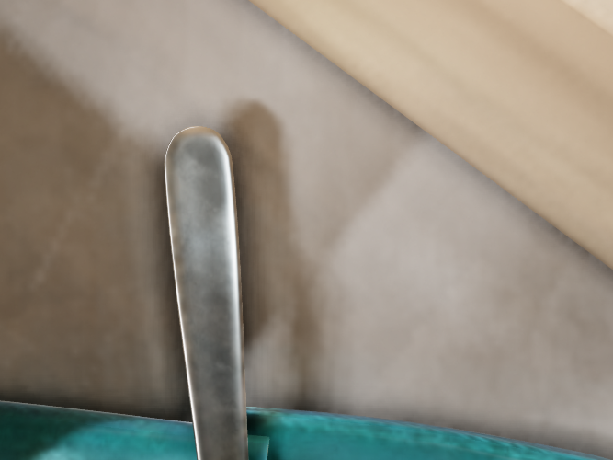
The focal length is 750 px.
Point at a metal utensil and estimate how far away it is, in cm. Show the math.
Pixel: (210, 221)
Edge pixels: (184, 363), (244, 358)
Size in pixels = √((244 - 184)² + (363 - 358)²) = 60 px
True size ≈ 1.1 cm
Distance from the camera = focal length × true size / size in pixels = 750 × 1.1 / 60 = 13.8 cm
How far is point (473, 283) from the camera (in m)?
0.15
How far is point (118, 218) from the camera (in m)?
0.16
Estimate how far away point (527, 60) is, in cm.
7.4
